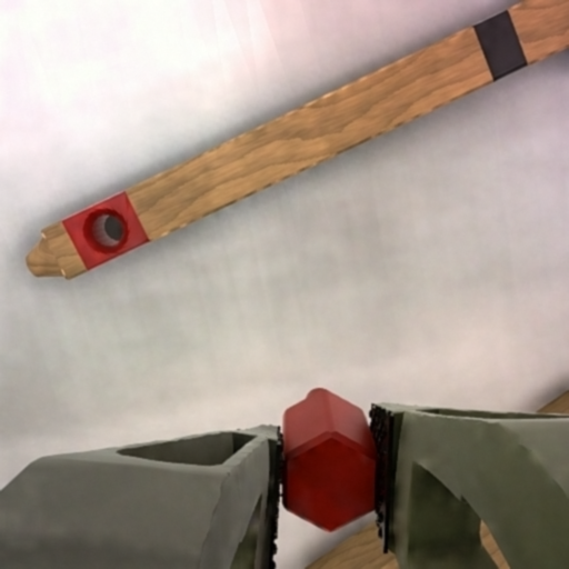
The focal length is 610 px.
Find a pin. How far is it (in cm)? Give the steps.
Location: (320, 468)
Opposite edges: (330, 392), (330, 532)
Size in the image = 532 - 392 = 140 px
Real size ≈ 2.6 cm
Distance = focal length × real size / size in the image = 610 × 2.6 / 140 = 11.3 cm
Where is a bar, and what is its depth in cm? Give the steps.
Location: (480, 61)
Opposite edges: (288, 112), (313, 166)
Size in the image = √((313 - 288)² + (166 - 112)²) = 60 px
Real size ≈ 1.6 cm
Distance = focal length × real size / size in the image = 610 × 1.6 / 60 = 16.3 cm
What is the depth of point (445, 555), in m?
0.09
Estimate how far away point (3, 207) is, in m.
0.20
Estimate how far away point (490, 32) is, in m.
0.16
